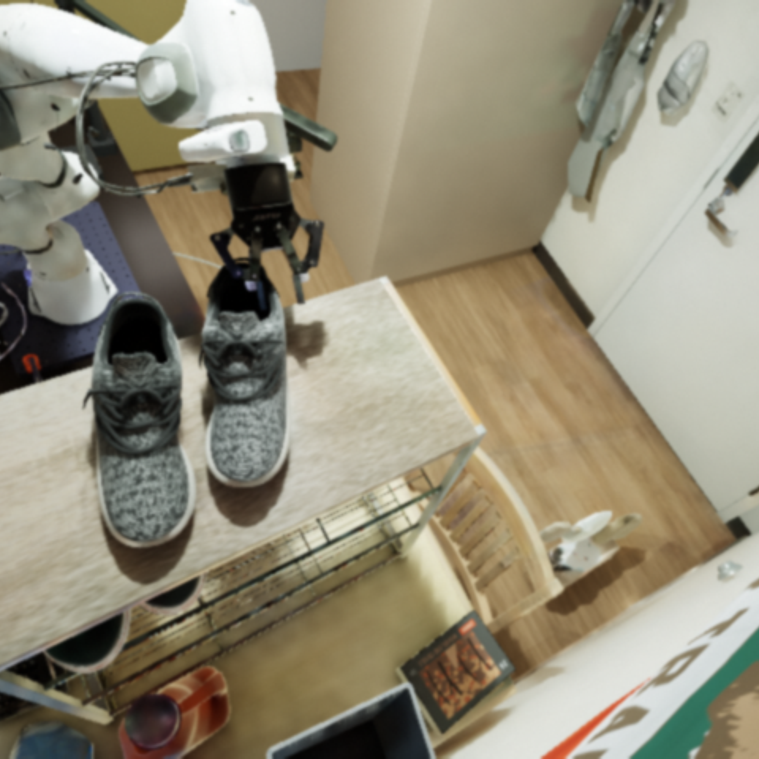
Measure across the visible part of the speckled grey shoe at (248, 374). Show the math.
Physical size ≈ 9.1 cm
Opposite edges: (209, 378), (285, 372)
Apparent size = √((285 − 209)² + (378 − 372)²) = 76 px
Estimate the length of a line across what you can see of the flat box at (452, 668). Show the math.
Physical size ≈ 14.4 cm
Opposite edges: (432, 642), (478, 701)
Apparent size = √((478 − 432)² + (701 − 642)²) = 75 px
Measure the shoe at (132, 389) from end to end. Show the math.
Physical size ≈ 29.1 cm
Opposite edges: (122, 294), (150, 545)
Apparent size = √((150 − 122)² + (545 − 294)²) = 253 px
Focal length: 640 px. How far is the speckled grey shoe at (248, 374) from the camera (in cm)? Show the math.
Distance from the camera = focal length × physical size ÷ apparent size = 640 × 9.1 ÷ 76 = 76.6 cm
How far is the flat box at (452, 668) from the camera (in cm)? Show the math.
Distance from the camera = focal length × physical size ÷ apparent size = 640 × 14.4 ÷ 75 = 122.9 cm
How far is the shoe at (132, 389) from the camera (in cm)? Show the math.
Distance from the camera = focal length × physical size ÷ apparent size = 640 × 29.1 ÷ 253 = 73.6 cm
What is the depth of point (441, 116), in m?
2.032
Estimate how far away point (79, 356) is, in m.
1.475
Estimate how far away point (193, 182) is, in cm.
81.5
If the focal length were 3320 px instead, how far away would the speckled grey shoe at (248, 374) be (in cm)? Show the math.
Distance from the camera = focal length × physical size ÷ apparent size = 3320 × 9.1 ÷ 76 = 397.5 cm
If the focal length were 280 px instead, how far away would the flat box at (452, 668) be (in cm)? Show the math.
Distance from the camera = focal length × physical size ÷ apparent size = 280 × 14.4 ÷ 75 = 53.8 cm
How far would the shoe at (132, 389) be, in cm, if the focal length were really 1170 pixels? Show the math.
Distance from the camera = focal length × physical size ÷ apparent size = 1170 × 29.1 ÷ 253 = 134.6 cm
